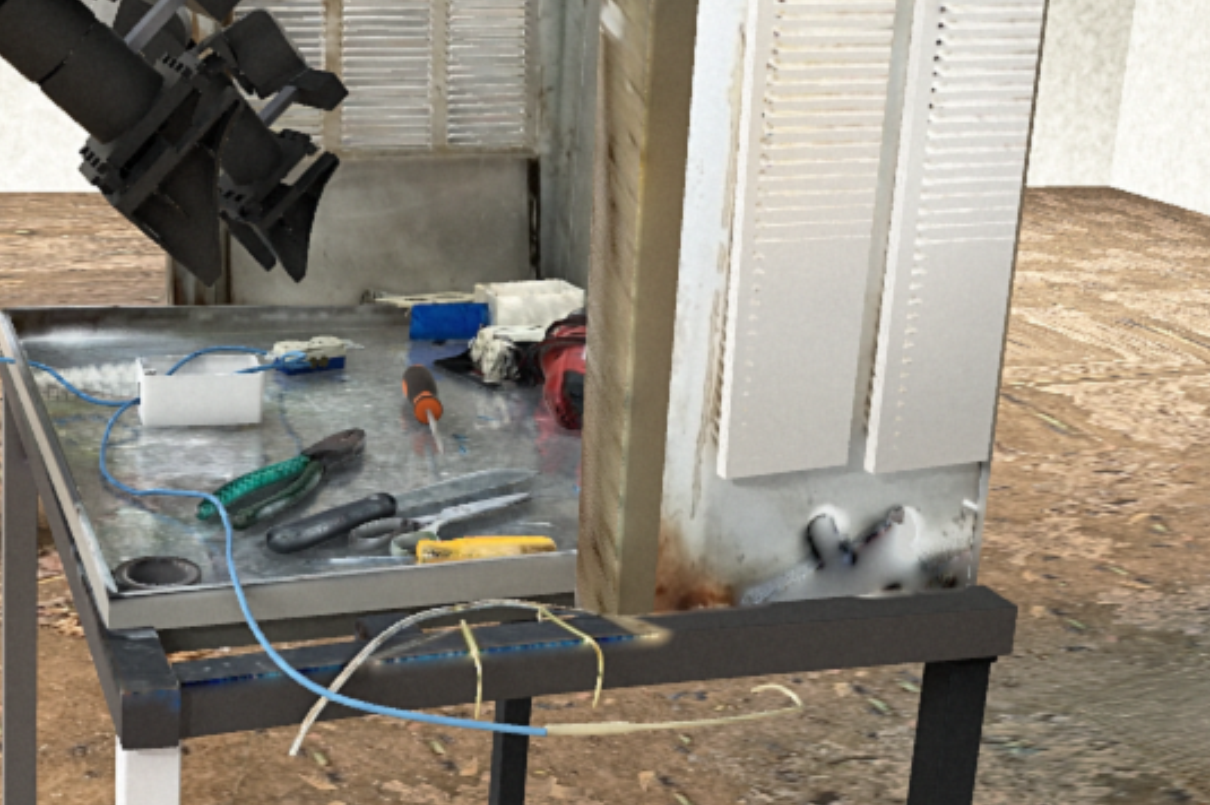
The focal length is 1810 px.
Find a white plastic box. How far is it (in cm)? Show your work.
Position in the image: (206, 381)
Edges: (138, 391), (264, 391)
Apparent size = 264 − 138 = 126 px
Physical size ≈ 10.6 cm
Depth = focal length × physical size ÷ apparent size = 1810 × 10.6 ÷ 126 = 152.3 cm
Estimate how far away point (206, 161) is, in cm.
109.8
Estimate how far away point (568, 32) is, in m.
1.972
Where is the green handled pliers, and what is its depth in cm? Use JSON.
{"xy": [353, 446], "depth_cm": 148.0}
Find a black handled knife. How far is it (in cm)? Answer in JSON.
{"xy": [304, 537], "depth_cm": 128.2}
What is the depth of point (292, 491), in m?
1.374
